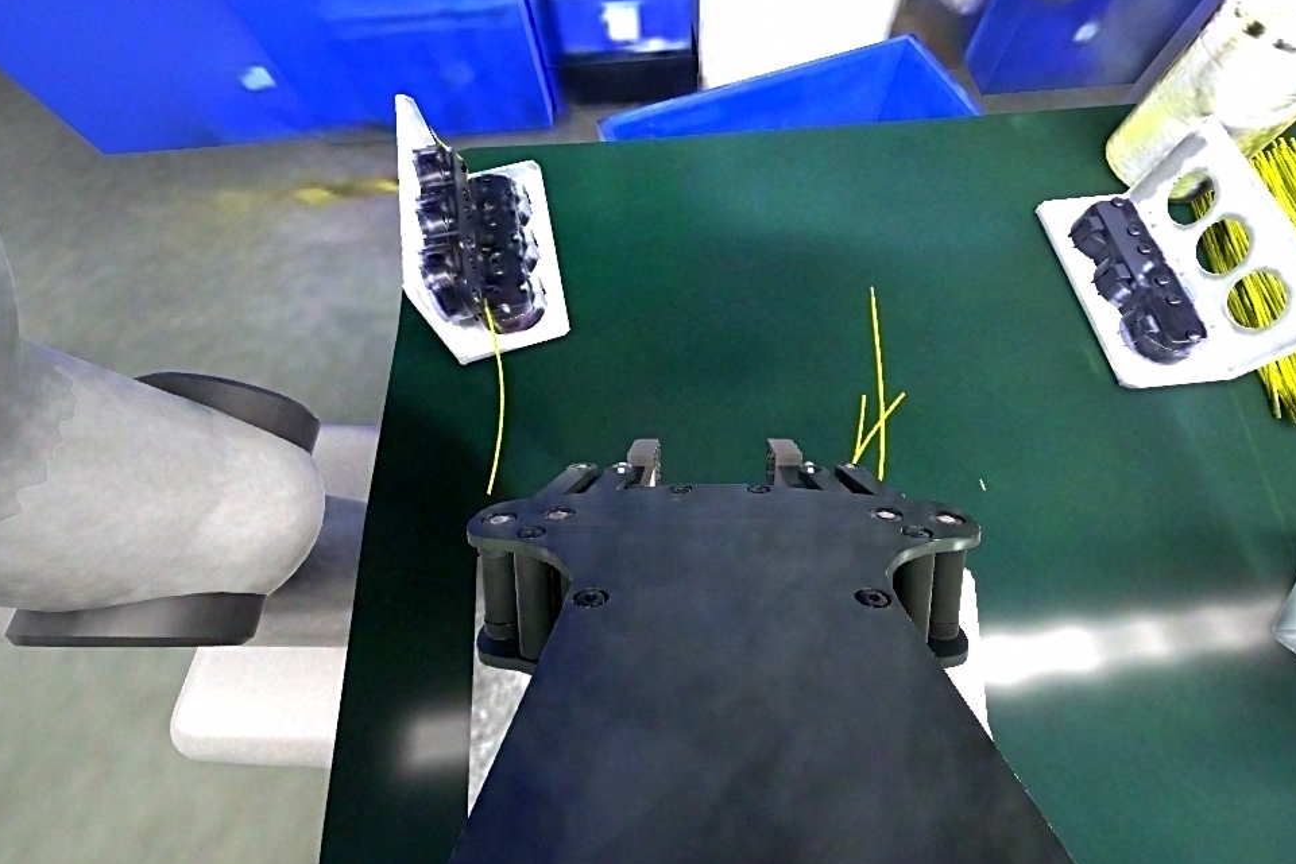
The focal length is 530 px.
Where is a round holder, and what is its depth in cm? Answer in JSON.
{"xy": [1287, 57], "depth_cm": 36.9}
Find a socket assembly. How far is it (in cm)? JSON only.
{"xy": [1146, 326], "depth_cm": 39.1}
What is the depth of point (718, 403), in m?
0.391
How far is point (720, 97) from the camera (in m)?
0.752
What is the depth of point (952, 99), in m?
0.744
